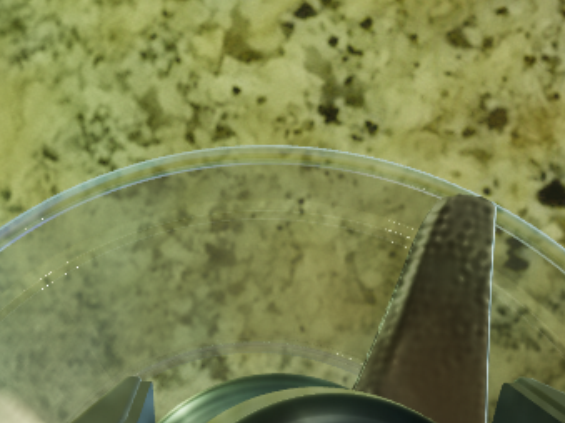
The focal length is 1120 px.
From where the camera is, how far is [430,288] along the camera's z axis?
22.4cm

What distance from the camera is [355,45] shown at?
42.9 centimetres

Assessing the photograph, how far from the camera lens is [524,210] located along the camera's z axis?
41.1 centimetres

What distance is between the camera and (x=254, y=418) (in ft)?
0.331

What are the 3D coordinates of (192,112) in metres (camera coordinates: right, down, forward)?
(-0.034, -0.037, 0.418)

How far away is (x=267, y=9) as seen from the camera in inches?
17.03

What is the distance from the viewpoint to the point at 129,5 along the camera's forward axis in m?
0.431

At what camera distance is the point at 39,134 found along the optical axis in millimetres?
413

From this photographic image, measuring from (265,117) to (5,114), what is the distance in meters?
0.098

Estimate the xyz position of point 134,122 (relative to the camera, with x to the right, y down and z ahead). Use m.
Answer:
(-0.055, -0.033, 0.416)

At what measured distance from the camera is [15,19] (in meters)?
0.427

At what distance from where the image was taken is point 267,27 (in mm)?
430

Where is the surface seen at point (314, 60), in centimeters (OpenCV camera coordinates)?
(1.2, -5.8, 42.6)

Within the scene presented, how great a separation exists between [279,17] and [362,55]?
0.117 ft
